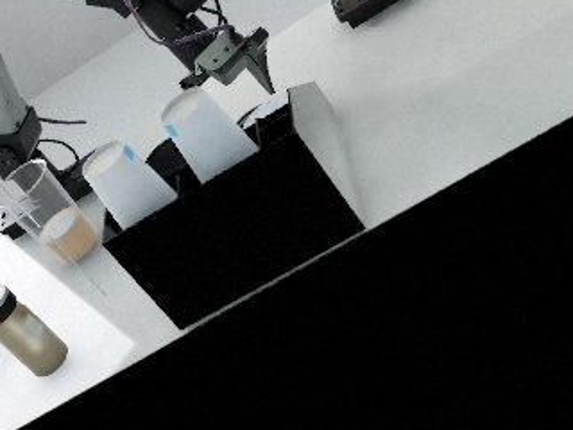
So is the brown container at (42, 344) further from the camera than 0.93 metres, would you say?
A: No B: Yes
B
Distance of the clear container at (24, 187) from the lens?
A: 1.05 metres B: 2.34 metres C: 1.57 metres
C
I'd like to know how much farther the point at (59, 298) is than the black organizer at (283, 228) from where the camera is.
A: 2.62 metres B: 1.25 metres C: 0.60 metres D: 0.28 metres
D
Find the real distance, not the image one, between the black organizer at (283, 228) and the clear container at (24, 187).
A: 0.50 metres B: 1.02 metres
A
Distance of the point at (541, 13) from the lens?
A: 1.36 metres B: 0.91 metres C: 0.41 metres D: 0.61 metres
A
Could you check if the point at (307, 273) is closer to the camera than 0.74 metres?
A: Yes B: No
B
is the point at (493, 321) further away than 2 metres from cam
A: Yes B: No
B
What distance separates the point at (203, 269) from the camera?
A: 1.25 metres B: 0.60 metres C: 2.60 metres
A
